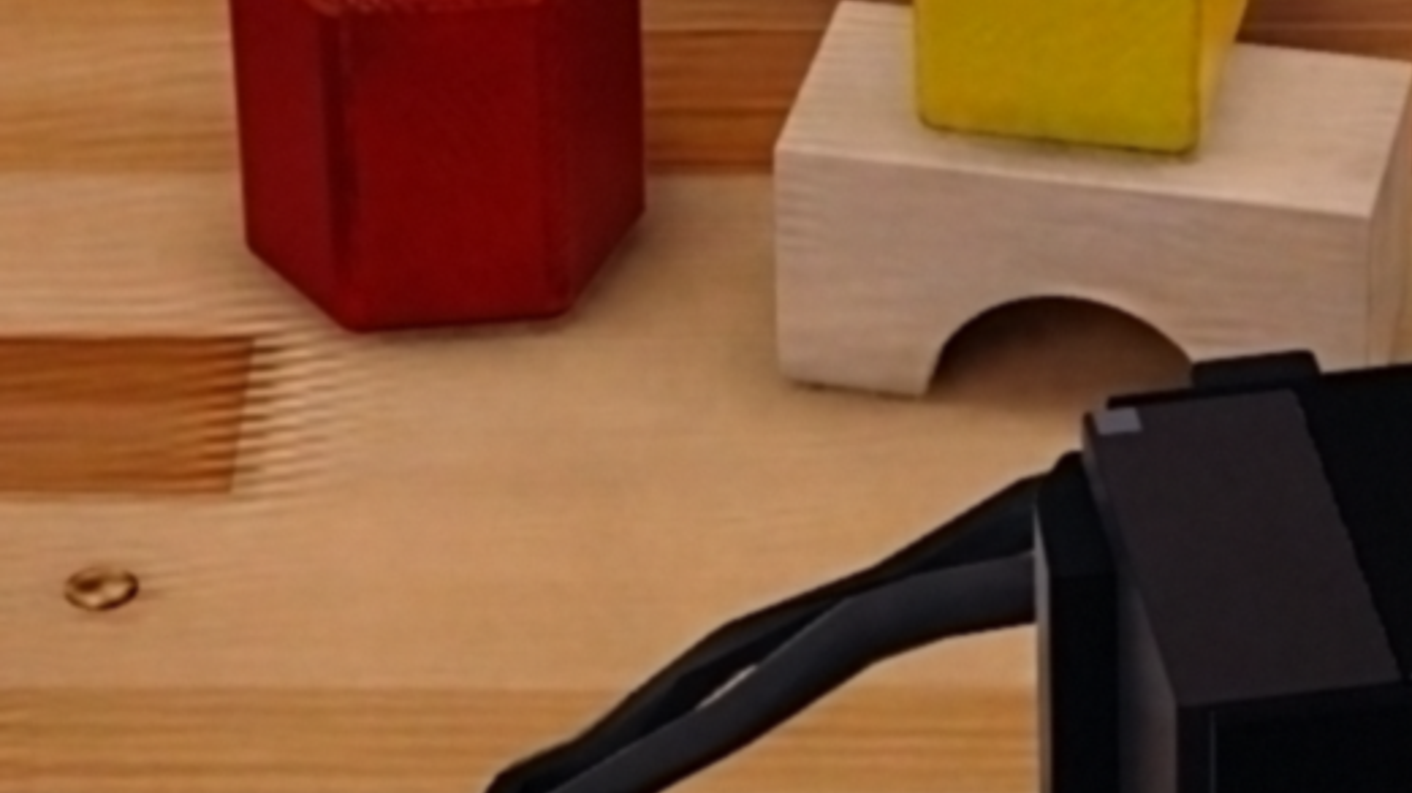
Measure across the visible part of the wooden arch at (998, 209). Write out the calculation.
True size: about 6.5 cm
Opposite edges: (774, 185), (1411, 256)
Size in the image = sqrt((1411 - 774)^2 + (256 - 185)^2) = 641 px
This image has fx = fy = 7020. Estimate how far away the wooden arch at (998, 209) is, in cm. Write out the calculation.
Depth = focal length * true size / size in the image = 7020 * 6.5 / 641 = 71.2 cm
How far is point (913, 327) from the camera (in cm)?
70.9
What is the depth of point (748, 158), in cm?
75.3
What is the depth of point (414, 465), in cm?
70.6
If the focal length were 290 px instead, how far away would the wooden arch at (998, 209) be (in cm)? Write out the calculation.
Depth = focal length * true size / size in the image = 290 * 6.5 / 641 = 2.9 cm
